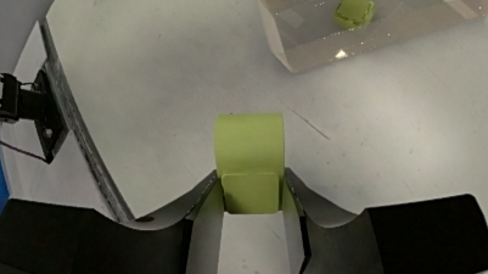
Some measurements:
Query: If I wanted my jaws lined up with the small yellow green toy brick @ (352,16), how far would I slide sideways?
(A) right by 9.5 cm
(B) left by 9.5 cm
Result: A
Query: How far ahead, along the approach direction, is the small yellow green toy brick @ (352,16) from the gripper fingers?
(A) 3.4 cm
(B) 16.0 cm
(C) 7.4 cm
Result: B
